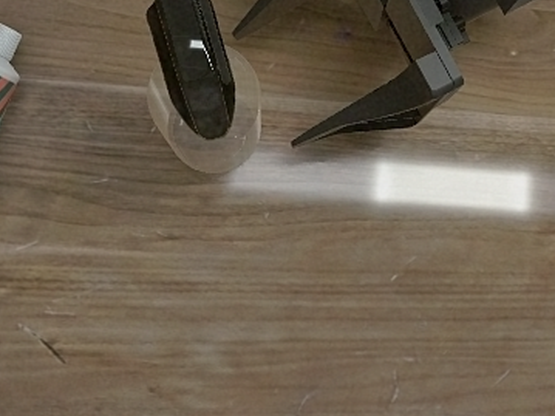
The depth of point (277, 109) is 46.9 cm.
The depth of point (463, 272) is 46.2 cm.
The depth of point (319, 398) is 45.3 cm.
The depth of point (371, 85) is 47.2 cm.
